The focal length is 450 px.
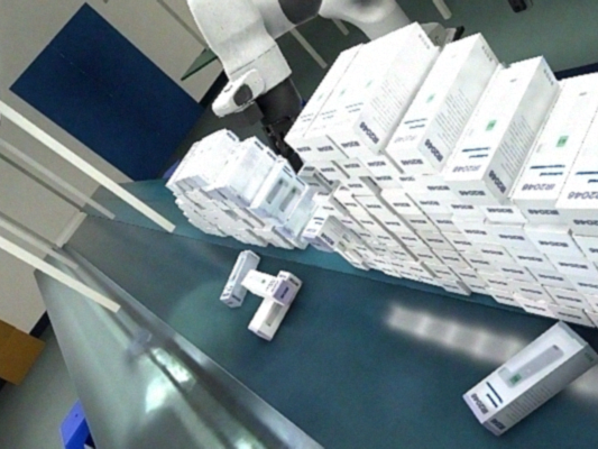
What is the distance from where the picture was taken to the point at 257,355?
1131 millimetres

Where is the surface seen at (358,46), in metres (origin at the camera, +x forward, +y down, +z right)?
(0.647, -0.252, 0.083)

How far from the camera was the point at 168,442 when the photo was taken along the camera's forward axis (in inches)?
45.54

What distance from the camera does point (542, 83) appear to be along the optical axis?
51.4 centimetres

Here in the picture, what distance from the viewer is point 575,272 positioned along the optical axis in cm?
53.6

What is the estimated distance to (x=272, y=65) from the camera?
0.654 m

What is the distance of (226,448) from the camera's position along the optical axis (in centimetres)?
99.6

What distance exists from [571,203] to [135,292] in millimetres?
1927

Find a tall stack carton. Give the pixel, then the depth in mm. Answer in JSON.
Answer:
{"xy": [494, 125], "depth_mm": 498}

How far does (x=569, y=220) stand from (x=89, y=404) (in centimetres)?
171.9

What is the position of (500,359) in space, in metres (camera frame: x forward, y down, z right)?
(0.705, 0.205, 0.306)

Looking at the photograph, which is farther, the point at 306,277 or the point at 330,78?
the point at 306,277

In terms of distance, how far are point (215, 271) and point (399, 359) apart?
0.893 metres

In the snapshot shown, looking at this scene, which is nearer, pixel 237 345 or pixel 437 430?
pixel 437 430

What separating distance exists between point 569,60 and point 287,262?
1.708 m

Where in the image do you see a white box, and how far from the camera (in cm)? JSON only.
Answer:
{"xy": [265, 286], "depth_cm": 110.6}

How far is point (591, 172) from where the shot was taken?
439 millimetres

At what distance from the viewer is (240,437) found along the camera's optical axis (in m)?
0.985

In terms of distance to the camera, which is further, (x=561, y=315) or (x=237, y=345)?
(x=237, y=345)
